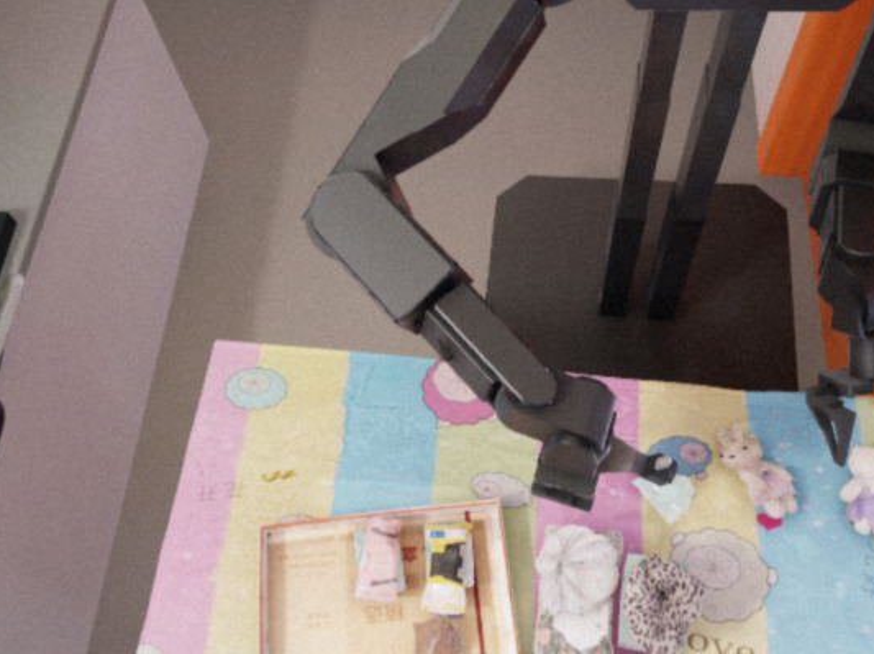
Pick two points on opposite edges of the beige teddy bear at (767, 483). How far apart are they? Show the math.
Physical span ≈ 12.2 cm
Edges: (727, 429), (790, 514)
Span in pixels = sqrt((790 - 727)^2 + (514 - 429)^2) = 106 px
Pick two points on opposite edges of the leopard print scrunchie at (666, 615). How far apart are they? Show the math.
Physical span ≈ 9.3 cm
Edges: (636, 641), (680, 567)
Span in pixels = sqrt((680 - 636)^2 + (641 - 567)^2) = 86 px
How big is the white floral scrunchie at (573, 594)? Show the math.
Physical span ≈ 9.6 cm
Edges: (576, 526), (576, 614)
Span in pixels = 614 - 526 = 88 px
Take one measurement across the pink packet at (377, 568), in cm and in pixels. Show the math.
Physical span ≈ 10.2 cm
Edges: (375, 601), (382, 516)
Span in pixels = sqrt((382 - 375)^2 + (601 - 516)^2) = 85 px
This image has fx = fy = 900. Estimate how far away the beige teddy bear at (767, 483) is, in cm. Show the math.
Depth = focal length * physical span / span in pixels = 900 * 12.2 / 106 = 103.6 cm
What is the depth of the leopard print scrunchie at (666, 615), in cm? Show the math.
Depth = focal length * physical span / span in pixels = 900 * 9.3 / 86 = 97.3 cm
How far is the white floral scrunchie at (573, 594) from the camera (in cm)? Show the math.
Depth = focal length * physical span / span in pixels = 900 * 9.6 / 88 = 98.2 cm
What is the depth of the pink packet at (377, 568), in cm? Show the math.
Depth = focal length * physical span / span in pixels = 900 * 10.2 / 85 = 108.0 cm
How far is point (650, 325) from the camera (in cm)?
180.6
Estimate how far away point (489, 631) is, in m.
1.07
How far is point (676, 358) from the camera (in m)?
1.77
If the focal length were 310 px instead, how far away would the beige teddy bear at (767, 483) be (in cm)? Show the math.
Depth = focal length * physical span / span in pixels = 310 * 12.2 / 106 = 35.7 cm
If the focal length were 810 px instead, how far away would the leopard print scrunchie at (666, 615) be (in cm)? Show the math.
Depth = focal length * physical span / span in pixels = 810 * 9.3 / 86 = 87.6 cm
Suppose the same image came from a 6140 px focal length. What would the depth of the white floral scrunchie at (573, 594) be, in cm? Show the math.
Depth = focal length * physical span / span in pixels = 6140 * 9.6 / 88 = 669.8 cm
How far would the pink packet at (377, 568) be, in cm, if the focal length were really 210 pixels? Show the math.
Depth = focal length * physical span / span in pixels = 210 * 10.2 / 85 = 25.2 cm
